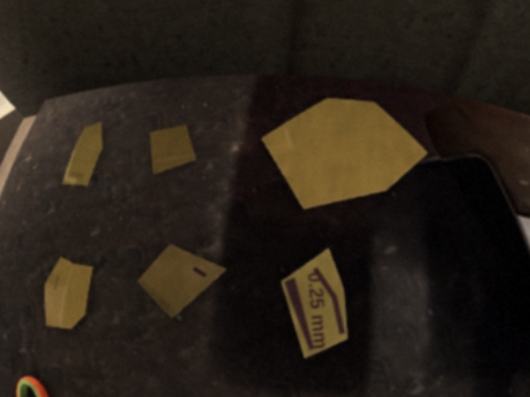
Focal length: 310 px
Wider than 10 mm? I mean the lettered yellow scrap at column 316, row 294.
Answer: yes
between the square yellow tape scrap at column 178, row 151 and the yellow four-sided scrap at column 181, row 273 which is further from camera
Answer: the square yellow tape scrap
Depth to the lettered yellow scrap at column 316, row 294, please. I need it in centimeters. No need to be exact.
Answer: 13 cm
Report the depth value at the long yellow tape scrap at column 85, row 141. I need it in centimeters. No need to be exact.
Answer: 15 cm
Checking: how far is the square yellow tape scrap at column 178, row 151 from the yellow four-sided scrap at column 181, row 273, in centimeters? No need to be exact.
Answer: 7 cm
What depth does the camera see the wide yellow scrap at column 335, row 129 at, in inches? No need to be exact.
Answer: 6 in
